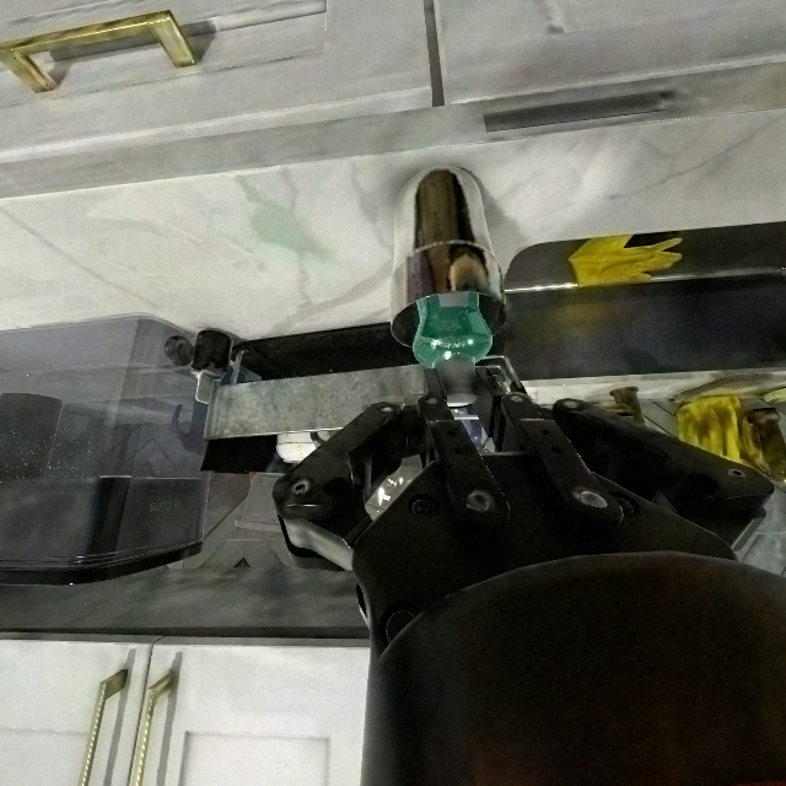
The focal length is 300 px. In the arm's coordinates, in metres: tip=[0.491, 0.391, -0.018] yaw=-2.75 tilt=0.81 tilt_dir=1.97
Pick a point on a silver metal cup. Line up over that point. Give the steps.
Silver metal cup: at (445, 202)
Going straight down, the gripper lands at: (452, 374)
Error right in the image ≈ -0.001 m
Error up in the image ≈ 0.030 m
Image right, in the arm's axes = (cos(yaw), sin(yaw)) = (cos(-2.75), sin(-2.75)) = (-0.924, -0.382)
Image up, in the arm's axes = (-sin(yaw), cos(yaw)) = (0.382, -0.924)
Move = error right × image right + error up × image up = -0.001 × (-0.924, -0.382) + 0.030 × (0.382, -0.924) = (0.012, -0.027) m
New position = tip + move = (0.491, 0.391) + (0.012, -0.027) = (0.503, 0.364) m
Length of the move = √(0.012² + (-0.027)²) = 0.030 m
Lined up before moving (within 0.02 m)? 0.030 ≥ 0.02, so no
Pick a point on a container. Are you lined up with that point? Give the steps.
Container: at (136, 563)
Going straight down, the gripper lands at: (452, 374)
Error right in the image ≈ -0.274 m
Error up in the image ≈ -0.144 m
Image right, in the arm's axes = (cos(yaw), sin(yaw)) = (cos(-2.75), sin(-2.75)) = (-0.924, -0.382)
Image up, in the arm's axes = (-sin(yaw), cos(yaw)) = (0.382, -0.924)
Move = error right × image right + error up × image up = -0.274 × (-0.924, -0.382) + (-0.144) × (0.382, -0.924) = (0.198, 0.238) m
New position = tip + move = (0.491, 0.391) + (0.198, 0.238) = (0.689, 0.629) m
Length of the move = √(0.198² + 0.238²) = 0.310 m
Lined up (within 0.02 m)? 0.310 ≥ 0.02, so no
